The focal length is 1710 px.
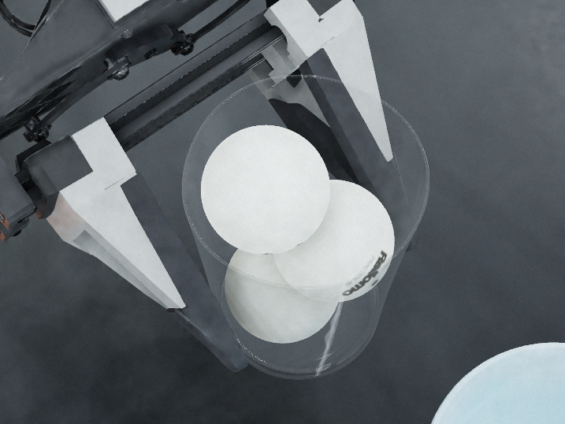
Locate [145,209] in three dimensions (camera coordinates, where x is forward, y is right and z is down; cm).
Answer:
(54.1, -4.4, -0.1)

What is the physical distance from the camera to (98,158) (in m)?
0.536

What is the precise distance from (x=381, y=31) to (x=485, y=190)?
0.296 feet

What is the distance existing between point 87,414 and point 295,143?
0.729 feet

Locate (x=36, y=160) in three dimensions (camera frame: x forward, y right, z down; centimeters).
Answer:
(53.4, -7.7, -1.6)

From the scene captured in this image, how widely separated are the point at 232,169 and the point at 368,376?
0.213 metres

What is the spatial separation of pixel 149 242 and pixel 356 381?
17.7 centimetres

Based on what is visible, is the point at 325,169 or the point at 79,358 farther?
the point at 79,358

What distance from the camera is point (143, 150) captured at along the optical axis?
2.428 ft

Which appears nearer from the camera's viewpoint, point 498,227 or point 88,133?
point 88,133

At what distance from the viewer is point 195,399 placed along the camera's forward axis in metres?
0.690

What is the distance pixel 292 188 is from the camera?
1.645 ft

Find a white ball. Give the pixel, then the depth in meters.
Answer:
(258, 174), 0.500 meters

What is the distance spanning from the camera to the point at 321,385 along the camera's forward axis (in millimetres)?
693

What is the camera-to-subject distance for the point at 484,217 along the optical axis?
726 millimetres

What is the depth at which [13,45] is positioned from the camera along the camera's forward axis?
0.764m

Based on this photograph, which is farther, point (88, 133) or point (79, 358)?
point (79, 358)

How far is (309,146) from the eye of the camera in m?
0.513
